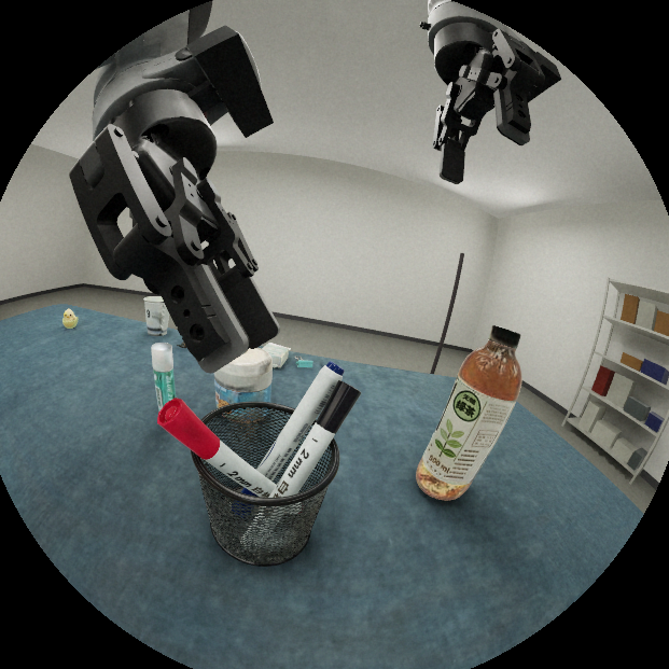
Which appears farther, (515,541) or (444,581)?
(515,541)

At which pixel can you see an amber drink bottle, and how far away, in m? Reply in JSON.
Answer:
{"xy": [490, 410], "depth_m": 0.173}

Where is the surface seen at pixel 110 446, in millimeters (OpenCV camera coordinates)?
(-234, 116, 163)

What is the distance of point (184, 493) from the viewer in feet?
0.513

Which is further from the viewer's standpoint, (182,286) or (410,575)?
(410,575)

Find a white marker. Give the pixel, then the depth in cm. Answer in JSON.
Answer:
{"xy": [267, 464], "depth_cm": 15.0}

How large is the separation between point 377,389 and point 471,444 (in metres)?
0.285

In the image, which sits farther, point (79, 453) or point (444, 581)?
point (79, 453)

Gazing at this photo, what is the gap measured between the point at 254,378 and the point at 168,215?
219 millimetres

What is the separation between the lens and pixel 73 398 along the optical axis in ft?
0.630

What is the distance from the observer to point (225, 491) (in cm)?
8.9

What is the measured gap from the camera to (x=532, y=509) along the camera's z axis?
0.176 metres

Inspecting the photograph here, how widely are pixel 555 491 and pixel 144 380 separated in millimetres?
633

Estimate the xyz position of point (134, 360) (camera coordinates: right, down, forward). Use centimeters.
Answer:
(-36.2, 4.5, 34.3)

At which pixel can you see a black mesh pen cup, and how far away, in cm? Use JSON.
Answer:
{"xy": [225, 527], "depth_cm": 10.3}

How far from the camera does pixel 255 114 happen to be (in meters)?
0.120

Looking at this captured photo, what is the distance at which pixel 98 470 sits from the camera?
0.426 feet

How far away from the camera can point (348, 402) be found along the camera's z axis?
0.143 meters

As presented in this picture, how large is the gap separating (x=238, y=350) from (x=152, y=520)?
0.593ft

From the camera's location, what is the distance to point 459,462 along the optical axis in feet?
0.618

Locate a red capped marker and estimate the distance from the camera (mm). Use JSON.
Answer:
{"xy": [221, 460], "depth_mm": 106}
